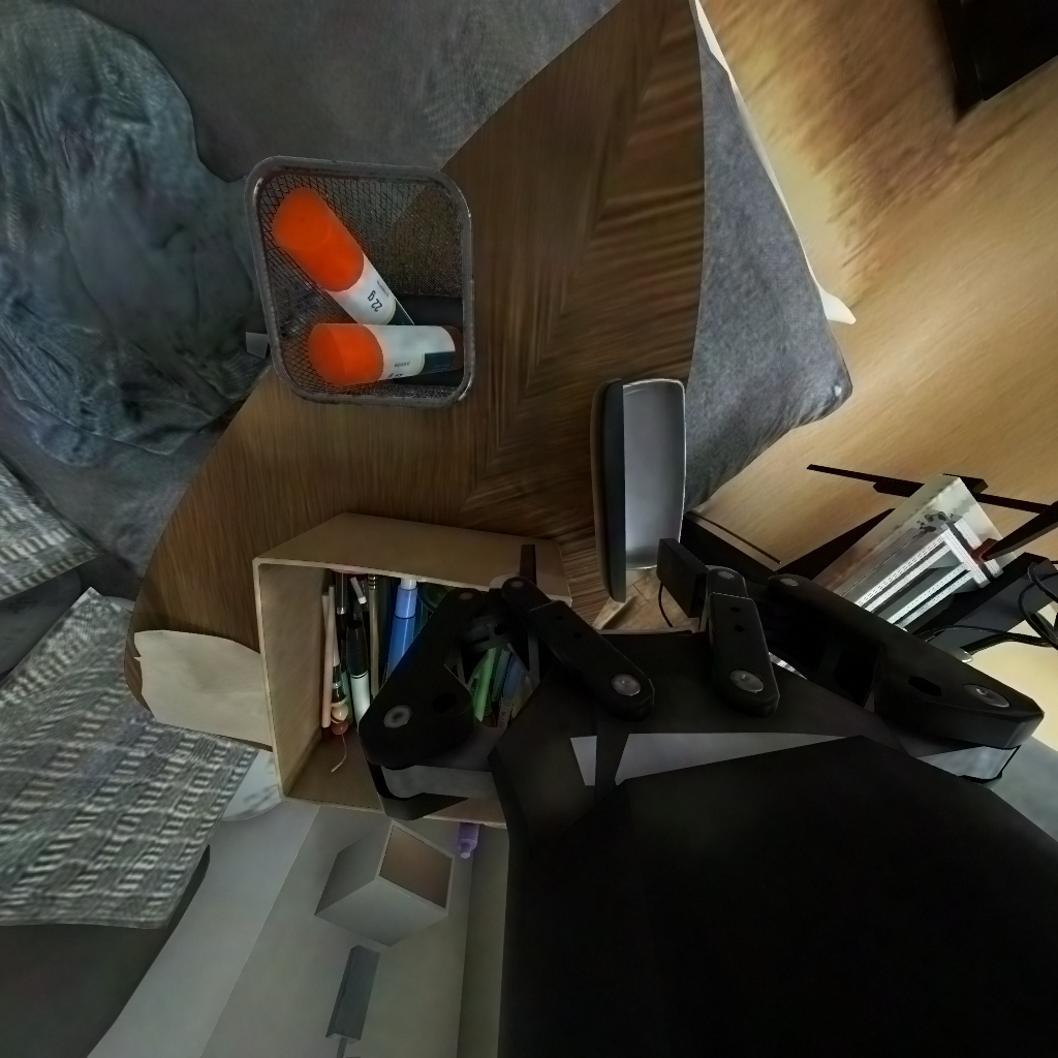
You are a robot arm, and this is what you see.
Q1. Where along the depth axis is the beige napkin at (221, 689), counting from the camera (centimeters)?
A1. 35.9 centimeters

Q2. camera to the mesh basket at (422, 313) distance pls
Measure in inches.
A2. 9.7 inches

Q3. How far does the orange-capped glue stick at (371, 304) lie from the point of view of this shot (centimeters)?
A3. 18.5 centimeters

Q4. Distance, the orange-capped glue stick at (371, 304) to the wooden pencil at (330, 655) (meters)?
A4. 0.272 meters

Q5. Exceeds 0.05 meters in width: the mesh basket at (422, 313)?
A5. yep

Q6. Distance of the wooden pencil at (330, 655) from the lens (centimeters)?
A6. 28.3 centimeters

